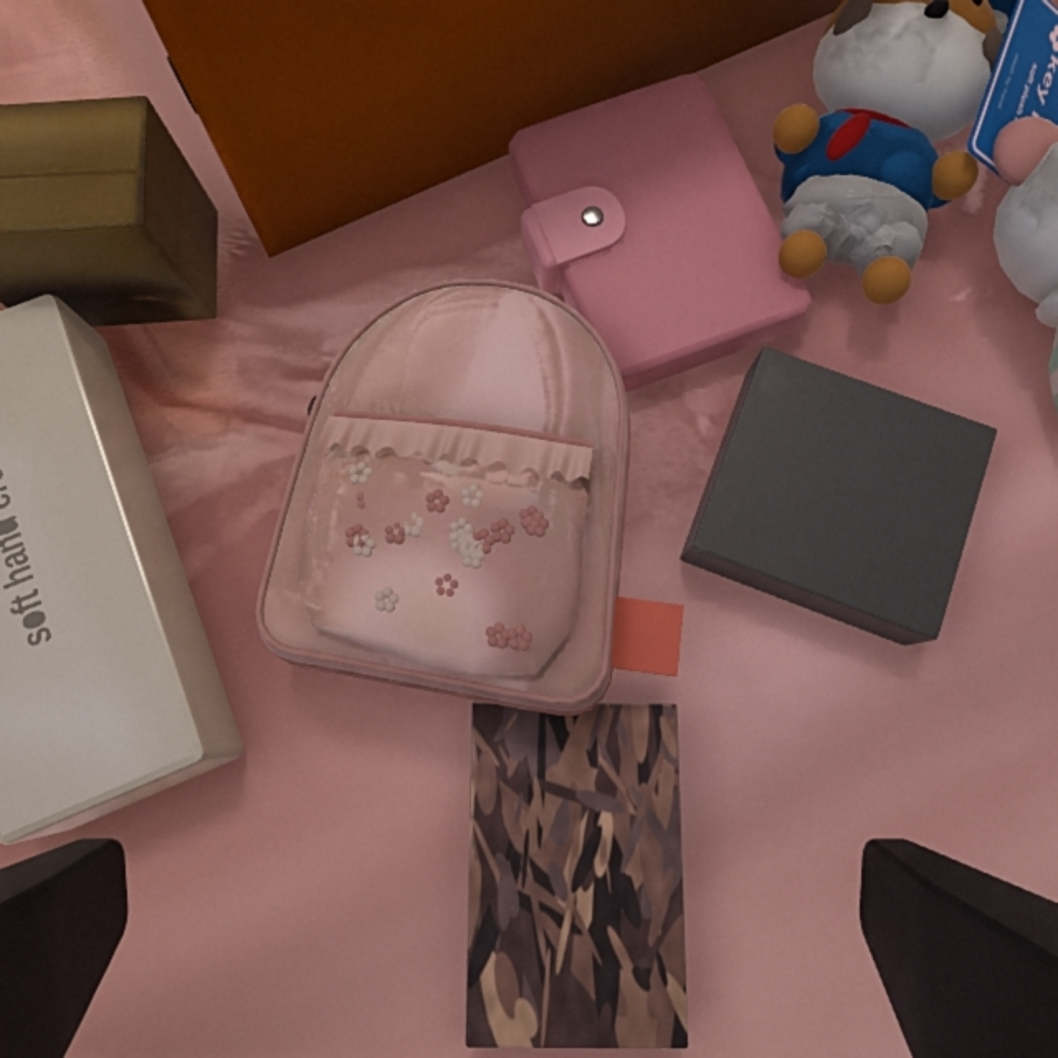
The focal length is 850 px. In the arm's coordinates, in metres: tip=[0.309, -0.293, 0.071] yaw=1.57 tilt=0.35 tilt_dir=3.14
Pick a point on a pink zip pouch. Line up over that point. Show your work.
Pink zip pouch: pixel (486, 435)
Spot straight below the gripper: (514, 788)
Gap right in the picture ≈ -0.007 m
Gap up in the picture ≈ 0.086 m
Picture right, in the arm's axes = (cos(yaw), sin(yaw)) = (cos(1.57), sin(1.57)) = (0.001, 1.000)
Picture up, in the arm's axes = (-sin(yaw), cos(yaw)) = (-1.000, 0.001)
Move = gap right × picture right + gap up × picture up = -0.007 × (0.001, 1.000) + 0.086 × (-1.000, 0.001) = (-0.086, -0.007) m
Target = tip + move = (0.309, -0.293) + (-0.086, -0.007) = (0.223, -0.300) m
Length of the move = √((-0.086)² + (-0.007)²) = 0.086 m
Lined up to begin with (within 0.02 m)? 0.086 ≥ 0.02, so no
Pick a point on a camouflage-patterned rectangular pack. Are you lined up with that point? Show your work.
Camouflage-patterned rectangular pack: pixel (571, 812)
Spot straight below the gripper: (514, 788)
Gap right in the picture ≈ 0.014 m
Gap up in the picture ≈ -0.006 m
Picture right, in the arm's axes = (cos(yaw), sin(yaw)) = (cos(1.57), sin(1.57)) = (0.001, 1.000)
Picture up, in the arm's axes = (-sin(yaw), cos(yaw)) = (-1.000, 0.001)
Move = gap right × picture right + gap up × picture up = 0.014 × (0.001, 1.000) + (-0.006) × (-1.000, 0.001) = (0.006, 0.014) m
Target = tip + move = (0.309, -0.293) + (0.006, 0.014) = (0.315, -0.279) m
Length of the move = √(0.006² + 0.014²) = 0.015 m
Lined up (within 0.02 m)? 0.015 < 0.02, so yes
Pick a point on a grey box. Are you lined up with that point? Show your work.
Grey box: pixel (820, 493)
Spot straight below the gripper: (514, 788)
Gap right in the picture ≈ 0.086 m
Gap up in the picture ≈ 0.079 m
Picture right, in the arm's axes = (cos(yaw), sin(yaw)) = (cos(1.57), sin(1.57)) = (0.001, 1.000)
Picture up, in the arm's axes = (-sin(yaw), cos(yaw)) = (-1.000, 0.001)
Move = gap right × picture right + gap up × picture up = 0.086 × (0.001, 1.000) + 0.079 × (-1.000, 0.001) = (-0.079, 0.086) m
Target = tip + move = (0.309, -0.293) + (-0.079, 0.086) = (0.230, -0.207) m
Length of the move = √((-0.079)² + 0.086²) = 0.117 m
Lined up (within 0.02 m)? 0.117 ≥ 0.02, so no
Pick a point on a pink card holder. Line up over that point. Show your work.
Pink card holder: pixel (643, 228)
Spot straight below the gripper: (514, 788)
Gap right in the picture ≈ 0.040 m
Gap up in the picture ≈ 0.165 m
Picture right, in the arm's axes = (cos(yaw), sin(yaw)) = (cos(1.57), sin(1.57)) = (0.001, 1.000)
Picture up, in the arm's axes = (-sin(yaw), cos(yaw)) = (-1.000, 0.001)
Move = gap right × picture right + gap up × picture up = 0.040 × (0.001, 1.000) + 0.165 × (-1.000, 0.001) = (-0.165, 0.040) m
Target = tip + move = (0.309, -0.293) + (-0.165, 0.040) = (0.144, -0.253) m
Length of the move = √((-0.165)² + 0.040²) = 0.170 m
Lined up to begin with (within 0.02 m)? 0.170 ≥ 0.02, so no
